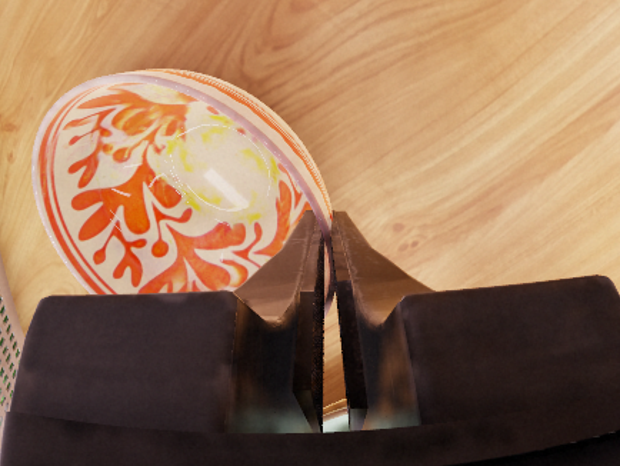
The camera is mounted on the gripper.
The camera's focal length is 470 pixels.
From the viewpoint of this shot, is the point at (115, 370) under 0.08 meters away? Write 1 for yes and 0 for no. 1
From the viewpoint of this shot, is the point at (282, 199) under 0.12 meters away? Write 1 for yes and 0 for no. 0
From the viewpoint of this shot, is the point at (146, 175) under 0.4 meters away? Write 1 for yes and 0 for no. 1
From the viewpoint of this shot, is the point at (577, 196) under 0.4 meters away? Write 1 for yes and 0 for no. 1
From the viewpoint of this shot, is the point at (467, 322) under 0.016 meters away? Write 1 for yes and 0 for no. 0
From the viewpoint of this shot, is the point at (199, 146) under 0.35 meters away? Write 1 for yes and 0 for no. 1
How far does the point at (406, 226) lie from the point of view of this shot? Roughly 0.205 meters
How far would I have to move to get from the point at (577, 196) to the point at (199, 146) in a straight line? Roughly 0.160 meters
